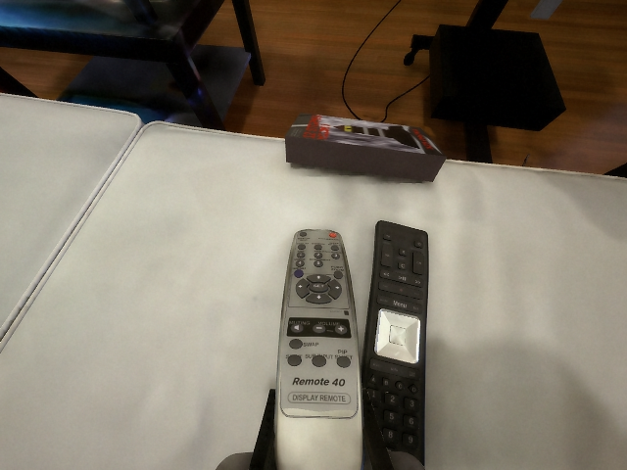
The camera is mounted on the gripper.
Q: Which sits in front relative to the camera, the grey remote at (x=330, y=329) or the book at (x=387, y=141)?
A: grey remote
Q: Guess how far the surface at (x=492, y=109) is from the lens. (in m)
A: 0.716
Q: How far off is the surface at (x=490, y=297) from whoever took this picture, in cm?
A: 18.6
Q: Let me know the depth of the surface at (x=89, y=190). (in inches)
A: 10.5
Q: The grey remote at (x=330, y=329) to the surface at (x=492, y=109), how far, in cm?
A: 100.2
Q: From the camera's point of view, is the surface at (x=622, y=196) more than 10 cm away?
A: Yes
